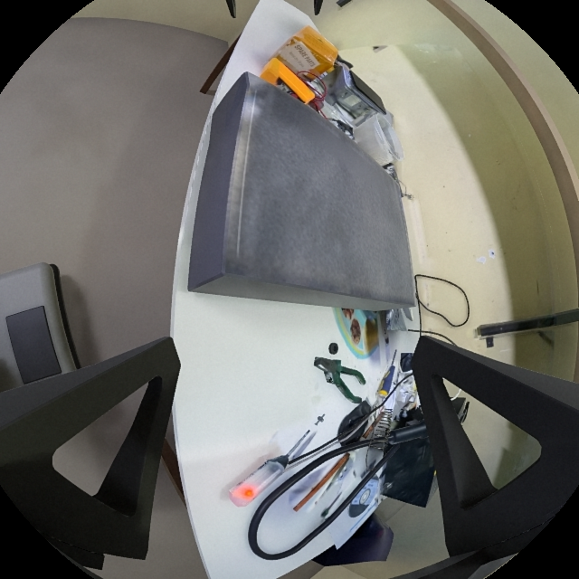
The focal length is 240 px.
The orange stick at (304, 499) vs the large dark grey box at (298, 231), which is nearer the lens?
(A) the orange stick
(B) the large dark grey box
(B)
The orange box at (298, 55) vs point (307, 147), which is nearer the lens?
(A) the orange box at (298, 55)
(B) point (307, 147)
(B)
Point (234, 283) vs point (389, 277), which is nearer the lens?
(A) point (389, 277)
(B) point (234, 283)
(B)
Point (360, 412) vs point (242, 219), which is nearer the lens?
(A) point (242, 219)
(B) point (360, 412)
(A)
Point (224, 238) vs point (425, 381), which is nearer the lens?
(A) point (425, 381)
(B) point (224, 238)
(A)
